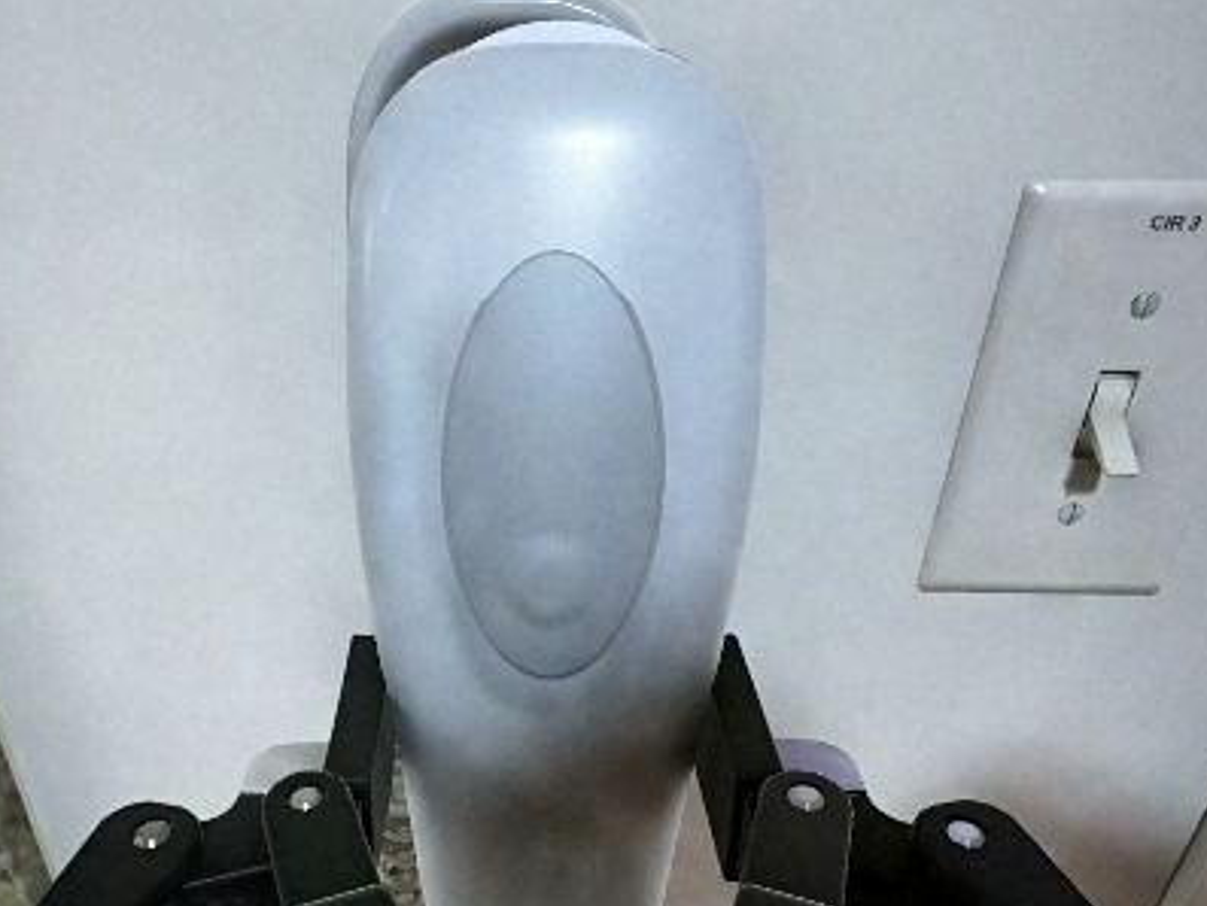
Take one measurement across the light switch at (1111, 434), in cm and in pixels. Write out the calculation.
Actual size ≈ 11.3 cm
Endpoints: (1069, 592), (1180, 179)
Apparent size = √((1180 − 1069)² + (592 − 179)²) = 428 px
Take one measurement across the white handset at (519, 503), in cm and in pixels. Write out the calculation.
Actual size ≈ 5.3 cm
Endpoints: (356, 503), (750, 503)
Apparent size = 750 − 356 = 394 px
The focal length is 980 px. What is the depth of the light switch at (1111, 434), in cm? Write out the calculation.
Distance from the camera = focal length × actual size ÷ apparent size = 980 × 11.3 ÷ 428 = 25.9 cm
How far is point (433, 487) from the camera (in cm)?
12.7
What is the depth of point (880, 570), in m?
0.289
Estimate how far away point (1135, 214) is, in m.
0.229
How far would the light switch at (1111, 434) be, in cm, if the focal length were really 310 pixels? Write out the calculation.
Distance from the camera = focal length × actual size ÷ apparent size = 310 × 11.3 ÷ 428 = 8.2 cm
